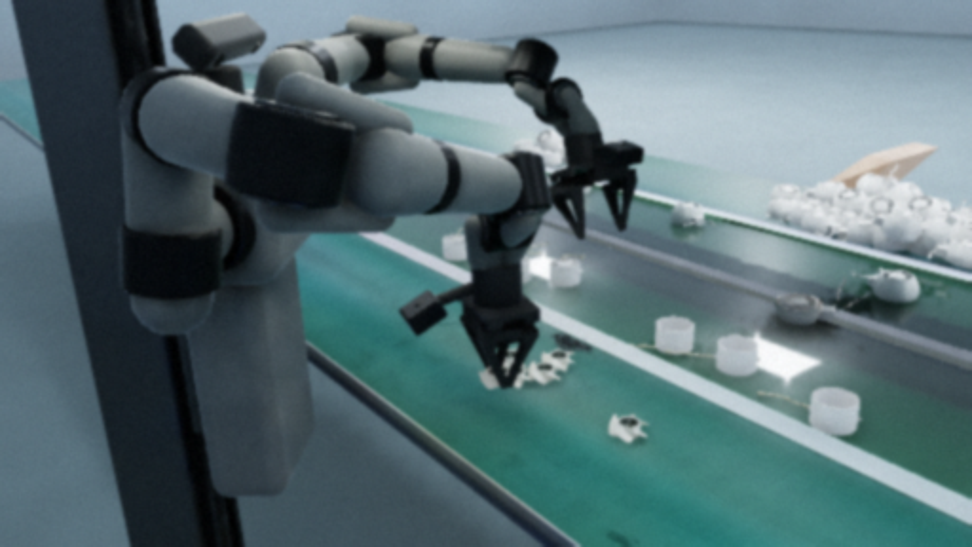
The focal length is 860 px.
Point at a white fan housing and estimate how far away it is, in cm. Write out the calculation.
Location: (737, 361)
Edges: (713, 356), (757, 356)
Span in the image = 757 − 713 = 44 px
Actual span ≈ 5.4 cm
Distance from the camera = focal length × actual span ÷ span in the image = 860 × 5.4 ÷ 44 = 105.5 cm
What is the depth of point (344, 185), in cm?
63.9
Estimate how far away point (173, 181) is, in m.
0.807
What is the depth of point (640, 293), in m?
1.362
